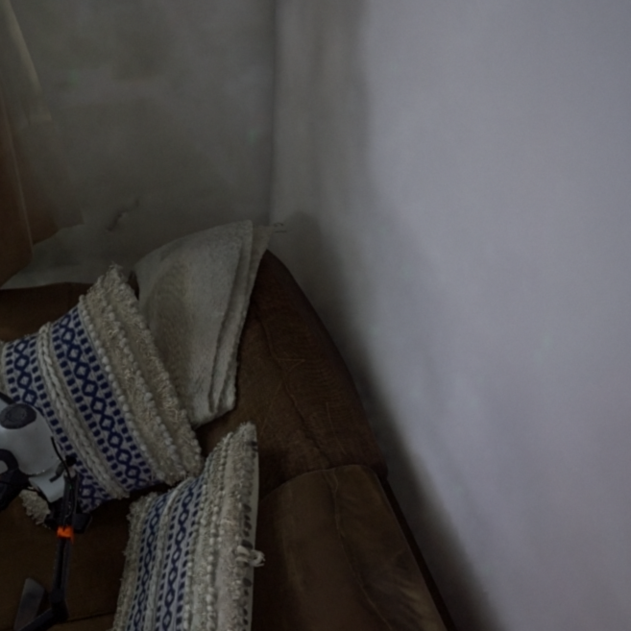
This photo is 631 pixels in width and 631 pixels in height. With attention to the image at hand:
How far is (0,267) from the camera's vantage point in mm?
2206

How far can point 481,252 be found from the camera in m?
1.432

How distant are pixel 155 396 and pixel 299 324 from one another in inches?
14.21

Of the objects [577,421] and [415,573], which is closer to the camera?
[577,421]

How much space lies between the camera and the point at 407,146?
1636mm

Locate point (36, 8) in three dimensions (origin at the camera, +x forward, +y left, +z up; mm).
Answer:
(2078, 638, 704)

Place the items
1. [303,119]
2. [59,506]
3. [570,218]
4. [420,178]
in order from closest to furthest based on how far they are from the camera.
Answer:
1. [570,218]
2. [420,178]
3. [59,506]
4. [303,119]

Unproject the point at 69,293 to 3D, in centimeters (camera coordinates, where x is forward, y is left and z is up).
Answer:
(226.3, 61.6, 5.5)

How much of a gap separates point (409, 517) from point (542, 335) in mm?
816

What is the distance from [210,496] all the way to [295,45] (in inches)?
42.88

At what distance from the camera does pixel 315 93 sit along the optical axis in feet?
6.845

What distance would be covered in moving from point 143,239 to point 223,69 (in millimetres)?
569

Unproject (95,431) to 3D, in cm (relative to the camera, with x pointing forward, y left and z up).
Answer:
(202.4, 49.4, -26.1)

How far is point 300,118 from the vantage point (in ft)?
7.338

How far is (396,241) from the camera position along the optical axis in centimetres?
177.3

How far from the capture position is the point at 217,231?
217.3cm

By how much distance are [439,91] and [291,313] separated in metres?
0.747

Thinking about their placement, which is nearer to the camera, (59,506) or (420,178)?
(420,178)

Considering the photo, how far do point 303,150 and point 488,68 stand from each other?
0.986 m

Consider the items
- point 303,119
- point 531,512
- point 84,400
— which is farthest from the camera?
point 303,119

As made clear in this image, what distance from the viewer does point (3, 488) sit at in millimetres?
1827

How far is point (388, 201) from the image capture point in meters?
1.773

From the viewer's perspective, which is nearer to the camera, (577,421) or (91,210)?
(577,421)
